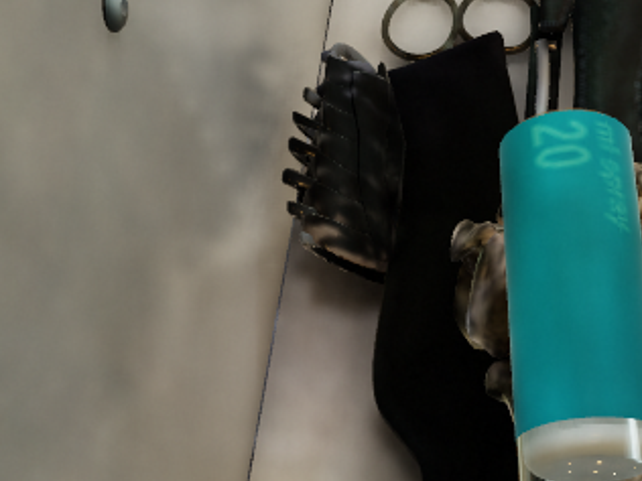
Relative to the camera, the point at column 352, row 457 sits at a depth of 298mm.
Relative to the camera, the small bottle at column 586, row 372 sits at a depth of 166mm.
Relative to the camera, the point at column 350, row 356 sits at a depth of 311mm.
Relative to the camera, the point at column 68, row 421 sits at a depth of 186mm.
Relative to the camera, the point at column 141, row 374 sits at a depth of 218mm.
Relative to the camera, the point at column 466, row 35 sits at a depth of 348mm.
